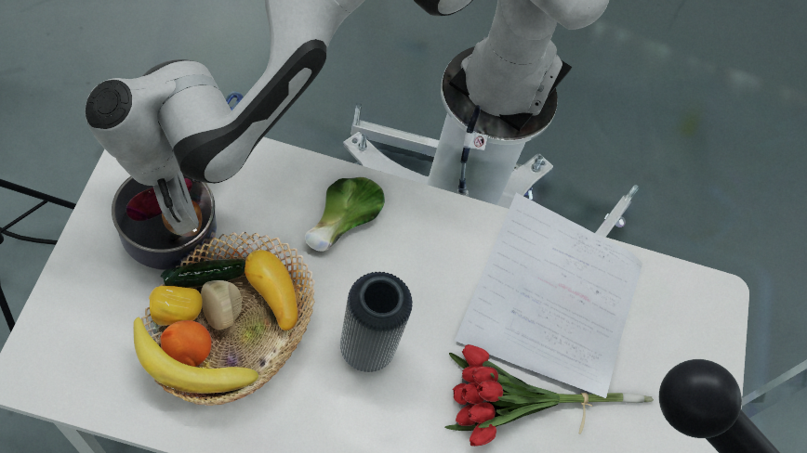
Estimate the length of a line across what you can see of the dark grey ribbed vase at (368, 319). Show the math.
Actual size ≈ 9.2 cm
Opposite edges: (345, 312), (403, 331)
Apparent size = √((403 − 345)² + (331 − 312)²) = 61 px
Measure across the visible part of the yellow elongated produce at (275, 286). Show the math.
Actual size ≈ 13.8 cm
Opposite edges: (251, 251), (297, 318)
Apparent size = √((297 − 251)² + (318 − 251)²) = 81 px
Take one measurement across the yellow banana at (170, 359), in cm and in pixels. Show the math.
Actual size ≈ 16.9 cm
Opposite edges: (134, 342), (235, 389)
Apparent size = √((235 − 134)² + (389 − 342)²) = 111 px
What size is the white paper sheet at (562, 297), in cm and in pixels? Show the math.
Actual size ≈ 26.7 cm
Opposite edges: (485, 266), (625, 323)
Apparent size = √((625 − 485)² + (323 − 266)²) = 151 px
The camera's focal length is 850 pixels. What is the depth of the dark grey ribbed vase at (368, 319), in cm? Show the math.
Distance = focal length × actual size / apparent size = 850 × 9.2 / 61 = 128.2 cm
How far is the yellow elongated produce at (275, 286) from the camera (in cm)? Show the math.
Distance = focal length × actual size / apparent size = 850 × 13.8 / 81 = 144.8 cm
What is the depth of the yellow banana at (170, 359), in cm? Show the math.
Distance = focal length × actual size / apparent size = 850 × 16.9 / 111 = 129.4 cm
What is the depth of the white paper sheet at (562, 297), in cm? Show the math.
Distance = focal length × actual size / apparent size = 850 × 26.7 / 151 = 150.3 cm
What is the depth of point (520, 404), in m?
1.367
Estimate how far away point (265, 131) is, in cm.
115.4
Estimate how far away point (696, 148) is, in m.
2.655
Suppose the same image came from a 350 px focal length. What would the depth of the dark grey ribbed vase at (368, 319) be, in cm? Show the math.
Distance = focal length × actual size / apparent size = 350 × 9.2 / 61 = 52.8 cm
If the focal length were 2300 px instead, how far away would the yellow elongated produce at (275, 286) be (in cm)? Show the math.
Distance = focal length × actual size / apparent size = 2300 × 13.8 / 81 = 391.9 cm
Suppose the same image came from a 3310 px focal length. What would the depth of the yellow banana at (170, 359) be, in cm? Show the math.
Distance = focal length × actual size / apparent size = 3310 × 16.9 / 111 = 504.0 cm
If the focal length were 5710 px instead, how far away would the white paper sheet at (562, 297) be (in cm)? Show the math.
Distance = focal length × actual size / apparent size = 5710 × 26.7 / 151 = 1009.6 cm
